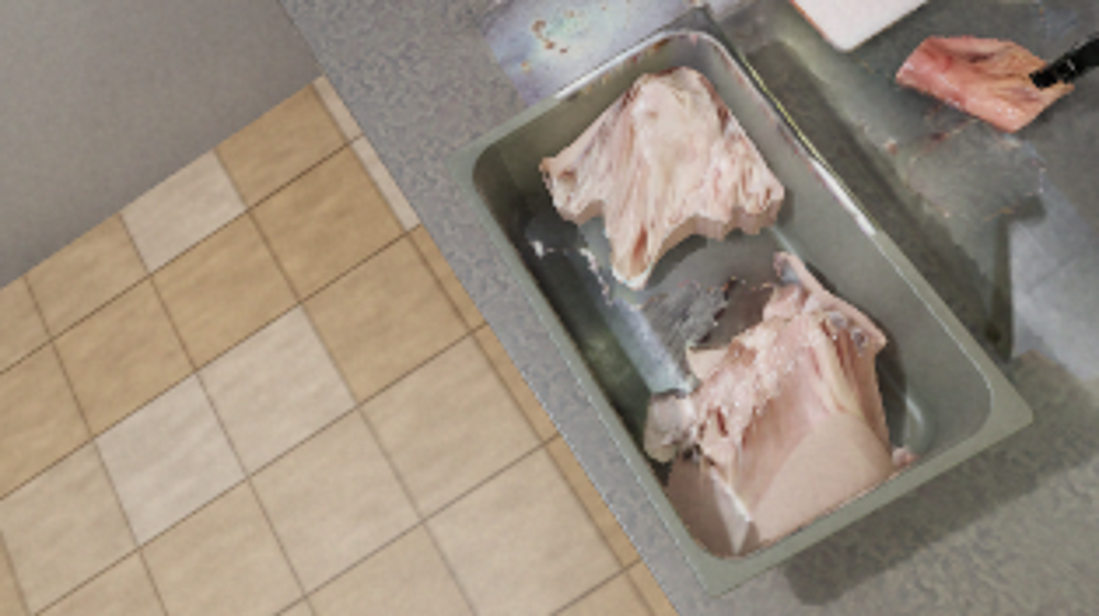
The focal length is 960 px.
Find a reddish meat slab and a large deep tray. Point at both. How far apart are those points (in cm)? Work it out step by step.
Reddish meat slab: at (978, 71), depth ≈ 107.2 cm
Large deep tray: at (981, 411), depth ≈ 85.3 cm
Gap across the image ≈ 37.9 cm
Depth gap = 107.2 − 85.3 = 21.9 cm
Distance = √(gap across the image² + depth gap²) = √(37.9² + 21.9²) = 43.8 cm
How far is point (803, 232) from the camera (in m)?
1.051
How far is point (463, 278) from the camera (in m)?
1.175
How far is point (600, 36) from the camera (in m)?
1.234
